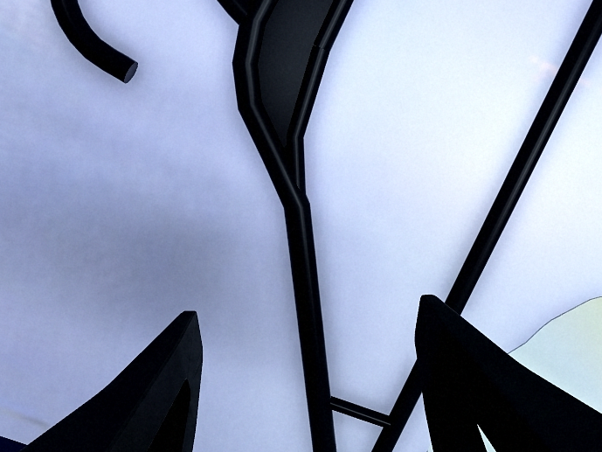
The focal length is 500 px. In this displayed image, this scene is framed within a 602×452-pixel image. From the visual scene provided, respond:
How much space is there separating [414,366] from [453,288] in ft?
0.153

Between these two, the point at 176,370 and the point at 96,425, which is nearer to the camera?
the point at 96,425

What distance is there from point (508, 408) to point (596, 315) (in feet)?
0.740

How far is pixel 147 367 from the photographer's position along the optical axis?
0.281 feet

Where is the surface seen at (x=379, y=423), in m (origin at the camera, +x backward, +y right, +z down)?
(-0.267, 0.042, 0.104)

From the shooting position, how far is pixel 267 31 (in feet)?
0.716

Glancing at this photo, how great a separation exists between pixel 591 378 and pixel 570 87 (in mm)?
145

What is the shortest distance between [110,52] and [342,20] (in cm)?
10.2

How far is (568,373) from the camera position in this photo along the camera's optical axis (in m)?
0.258

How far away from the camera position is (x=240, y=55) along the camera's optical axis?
21.8cm

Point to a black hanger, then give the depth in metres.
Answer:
(270, 101), 0.226 metres

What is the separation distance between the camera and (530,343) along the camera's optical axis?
0.862 ft

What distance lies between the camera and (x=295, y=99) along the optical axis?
22.5 cm

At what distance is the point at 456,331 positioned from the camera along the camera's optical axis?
0.091 metres

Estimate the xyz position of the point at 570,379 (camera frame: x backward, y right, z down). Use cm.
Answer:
(-25.8, 13.8, 7.9)

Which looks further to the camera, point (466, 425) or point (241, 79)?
point (241, 79)

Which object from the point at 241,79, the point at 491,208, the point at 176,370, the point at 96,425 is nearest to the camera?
the point at 96,425

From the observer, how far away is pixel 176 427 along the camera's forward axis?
3.96 inches
